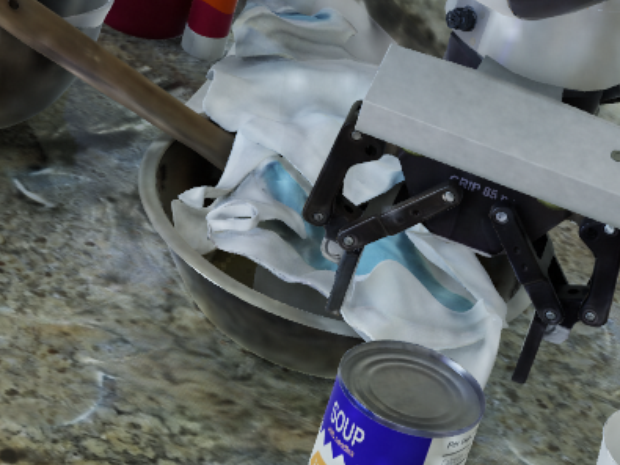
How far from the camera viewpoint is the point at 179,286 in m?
1.445

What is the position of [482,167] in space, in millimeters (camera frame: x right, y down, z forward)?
(72, -27, 1041)

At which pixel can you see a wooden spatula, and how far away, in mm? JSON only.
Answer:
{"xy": [187, 129], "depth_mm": 1437}

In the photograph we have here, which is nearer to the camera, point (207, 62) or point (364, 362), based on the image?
point (364, 362)

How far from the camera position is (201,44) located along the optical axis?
1.682 metres

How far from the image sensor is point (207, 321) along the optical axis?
4.666ft

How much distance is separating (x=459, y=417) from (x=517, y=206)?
124 mm

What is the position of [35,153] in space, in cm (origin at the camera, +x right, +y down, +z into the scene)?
(-16.9, -4.9, 152.9)

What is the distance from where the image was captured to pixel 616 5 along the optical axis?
1061 millimetres

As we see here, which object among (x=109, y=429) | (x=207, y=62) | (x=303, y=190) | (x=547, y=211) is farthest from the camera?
(x=207, y=62)

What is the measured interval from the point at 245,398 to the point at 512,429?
6.18 inches

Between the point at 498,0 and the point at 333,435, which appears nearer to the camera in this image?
the point at 498,0

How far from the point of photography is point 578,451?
1.407m

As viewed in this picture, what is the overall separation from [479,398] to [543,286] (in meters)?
0.094

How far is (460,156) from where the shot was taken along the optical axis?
3.414 feet

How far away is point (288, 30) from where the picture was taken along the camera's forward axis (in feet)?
5.098

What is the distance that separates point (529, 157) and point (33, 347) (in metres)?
0.416

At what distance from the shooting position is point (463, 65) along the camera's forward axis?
1.101 m
